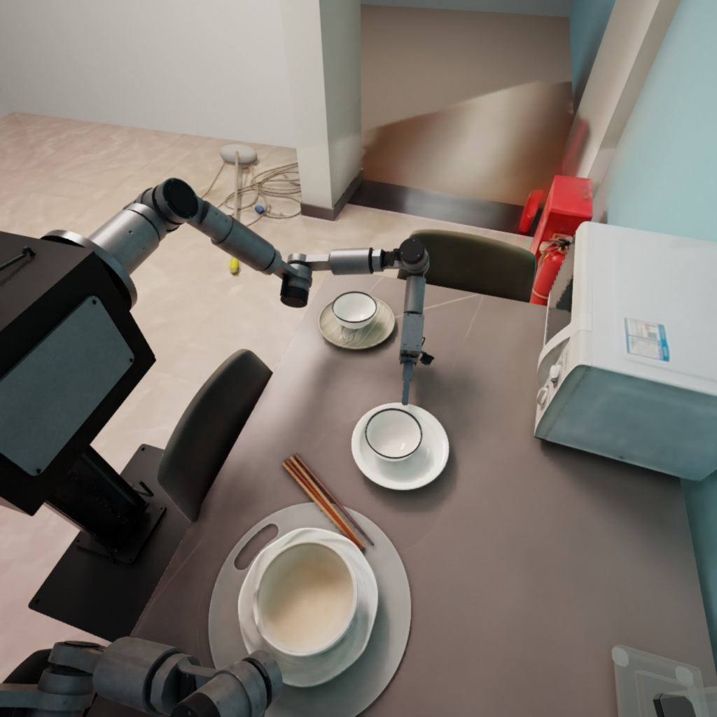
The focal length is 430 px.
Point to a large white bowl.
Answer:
[302,608]

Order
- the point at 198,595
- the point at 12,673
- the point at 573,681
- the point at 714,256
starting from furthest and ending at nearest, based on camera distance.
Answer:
the point at 714,256
the point at 198,595
the point at 573,681
the point at 12,673

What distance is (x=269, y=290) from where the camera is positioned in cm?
239.8

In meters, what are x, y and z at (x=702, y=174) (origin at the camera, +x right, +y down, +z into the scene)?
(0.958, -0.511, 1.204)

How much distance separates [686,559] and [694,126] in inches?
50.92

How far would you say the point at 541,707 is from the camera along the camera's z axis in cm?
64.3

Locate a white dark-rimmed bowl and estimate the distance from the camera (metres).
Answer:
(404,440), 0.911 metres

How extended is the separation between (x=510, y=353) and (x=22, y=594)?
5.651 ft

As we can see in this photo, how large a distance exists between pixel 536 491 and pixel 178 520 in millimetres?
989

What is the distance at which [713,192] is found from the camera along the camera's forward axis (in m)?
1.121

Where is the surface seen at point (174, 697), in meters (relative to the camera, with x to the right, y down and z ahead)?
(-0.190, 0.350, 0.447)

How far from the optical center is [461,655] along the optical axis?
685 millimetres

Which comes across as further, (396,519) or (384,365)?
(384,365)

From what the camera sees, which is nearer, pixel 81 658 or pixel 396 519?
pixel 81 658

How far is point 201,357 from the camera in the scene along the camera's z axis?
82.18 inches

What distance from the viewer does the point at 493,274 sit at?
1248mm

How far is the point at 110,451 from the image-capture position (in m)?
1.767

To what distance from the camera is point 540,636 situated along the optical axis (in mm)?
700

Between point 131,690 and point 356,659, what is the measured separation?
12.49 inches
